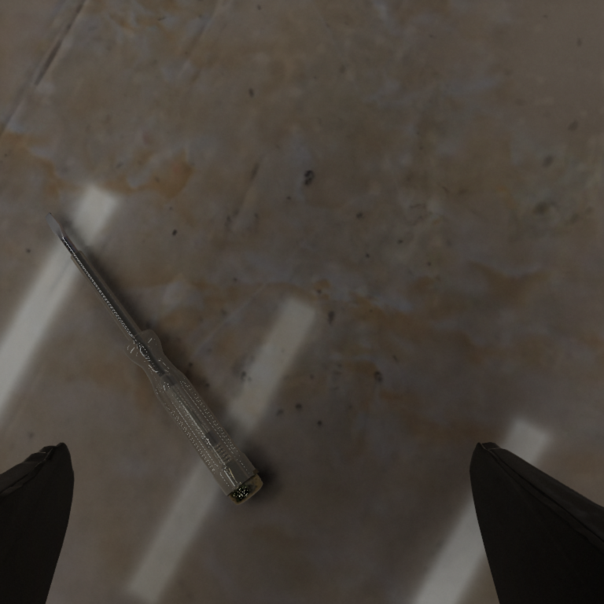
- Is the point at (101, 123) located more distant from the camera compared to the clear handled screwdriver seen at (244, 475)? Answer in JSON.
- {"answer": true}
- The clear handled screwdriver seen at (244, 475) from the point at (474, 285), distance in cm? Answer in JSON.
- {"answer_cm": 11.0}
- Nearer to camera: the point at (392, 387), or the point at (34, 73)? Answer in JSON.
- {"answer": "point at (392, 387)"}
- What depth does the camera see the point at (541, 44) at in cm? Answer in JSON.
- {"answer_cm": 24.1}
